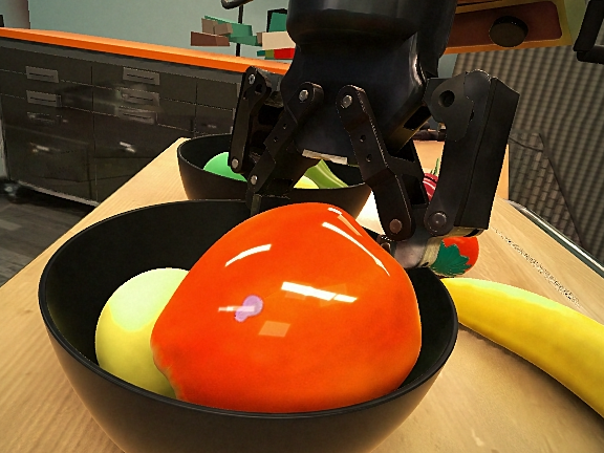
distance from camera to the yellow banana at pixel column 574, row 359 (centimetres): 24.2
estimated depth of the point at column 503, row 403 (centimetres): 24.0
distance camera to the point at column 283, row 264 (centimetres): 13.0
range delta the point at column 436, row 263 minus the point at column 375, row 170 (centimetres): 16.5
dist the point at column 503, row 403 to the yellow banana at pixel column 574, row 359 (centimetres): 4.3
